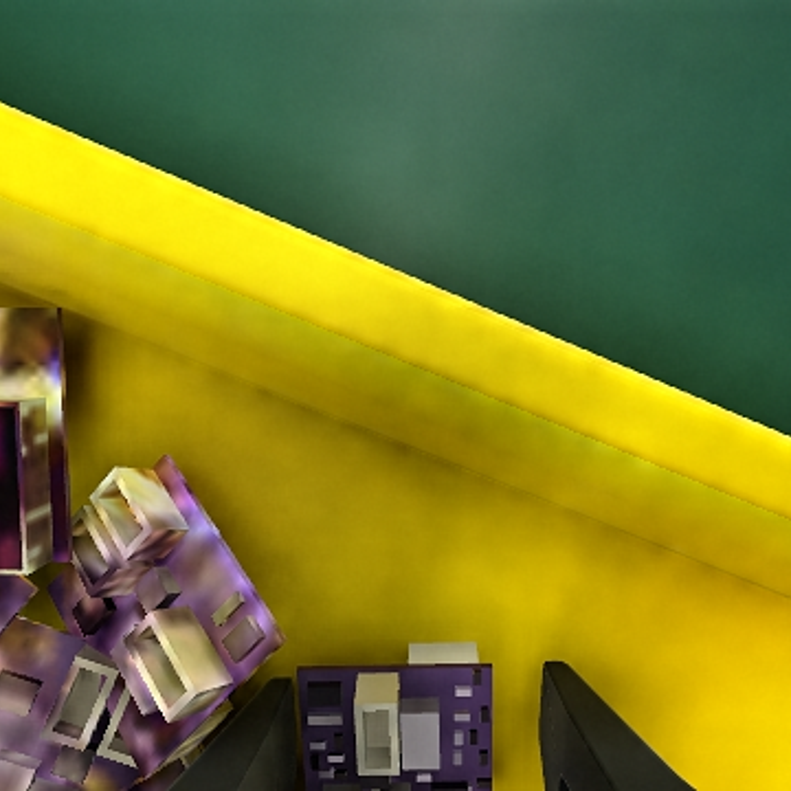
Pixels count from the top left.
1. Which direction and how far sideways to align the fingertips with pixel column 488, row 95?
right by 0.8cm
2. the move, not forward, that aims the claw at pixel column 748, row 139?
right by 3.9cm, then up by 7.6cm
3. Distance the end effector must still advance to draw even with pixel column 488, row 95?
1.1cm
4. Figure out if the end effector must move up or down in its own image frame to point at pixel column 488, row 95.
up
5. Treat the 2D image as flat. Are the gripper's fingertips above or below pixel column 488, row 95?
below
